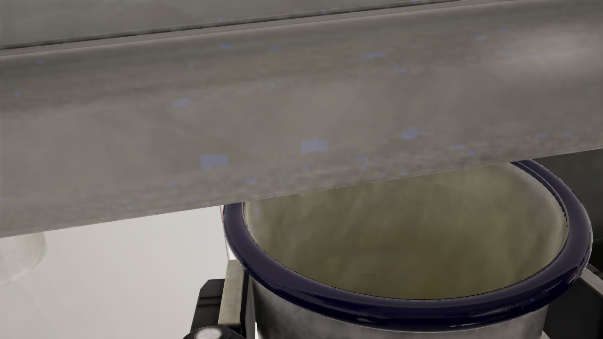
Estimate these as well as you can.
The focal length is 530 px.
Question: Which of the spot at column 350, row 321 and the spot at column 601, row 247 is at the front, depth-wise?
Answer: The spot at column 350, row 321

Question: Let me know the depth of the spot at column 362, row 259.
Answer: 197 millimetres

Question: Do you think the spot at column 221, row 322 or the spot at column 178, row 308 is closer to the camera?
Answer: The spot at column 221, row 322

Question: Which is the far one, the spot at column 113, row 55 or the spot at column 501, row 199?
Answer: The spot at column 501, row 199

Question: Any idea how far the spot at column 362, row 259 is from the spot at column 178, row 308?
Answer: 625 millimetres

